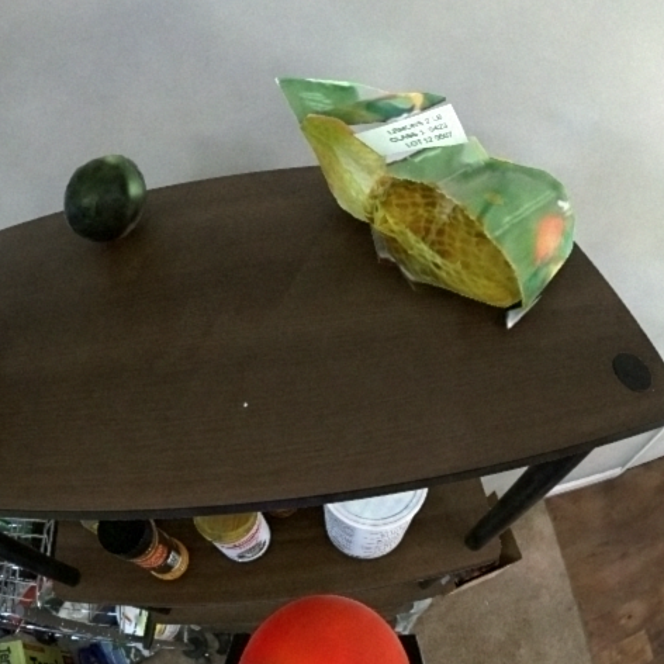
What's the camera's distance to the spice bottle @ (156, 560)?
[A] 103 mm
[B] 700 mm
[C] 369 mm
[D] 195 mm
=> [C] 369 mm
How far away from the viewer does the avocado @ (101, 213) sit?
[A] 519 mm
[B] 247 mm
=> [B] 247 mm
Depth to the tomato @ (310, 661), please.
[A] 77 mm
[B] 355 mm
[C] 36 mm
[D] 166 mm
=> [A] 77 mm
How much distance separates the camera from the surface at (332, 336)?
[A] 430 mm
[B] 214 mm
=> [B] 214 mm
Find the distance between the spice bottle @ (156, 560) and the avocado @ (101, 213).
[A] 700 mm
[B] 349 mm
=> [B] 349 mm
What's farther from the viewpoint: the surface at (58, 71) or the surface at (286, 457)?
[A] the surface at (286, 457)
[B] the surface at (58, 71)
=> [B] the surface at (58, 71)
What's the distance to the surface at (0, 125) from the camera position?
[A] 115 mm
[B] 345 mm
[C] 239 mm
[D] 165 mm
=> [B] 345 mm
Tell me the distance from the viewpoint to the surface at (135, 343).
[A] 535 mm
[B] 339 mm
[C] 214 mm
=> [C] 214 mm
